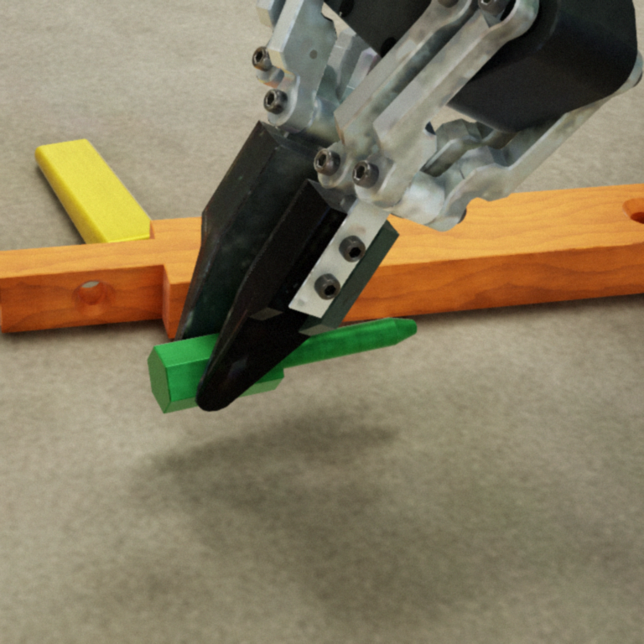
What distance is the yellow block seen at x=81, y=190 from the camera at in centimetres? 43.4
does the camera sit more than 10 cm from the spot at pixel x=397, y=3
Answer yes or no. yes
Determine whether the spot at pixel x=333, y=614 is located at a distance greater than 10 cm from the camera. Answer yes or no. yes
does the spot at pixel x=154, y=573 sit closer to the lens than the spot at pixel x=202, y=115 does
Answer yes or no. yes
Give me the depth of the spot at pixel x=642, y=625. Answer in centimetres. 33.0
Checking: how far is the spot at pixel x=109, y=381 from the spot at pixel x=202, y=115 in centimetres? 14.1
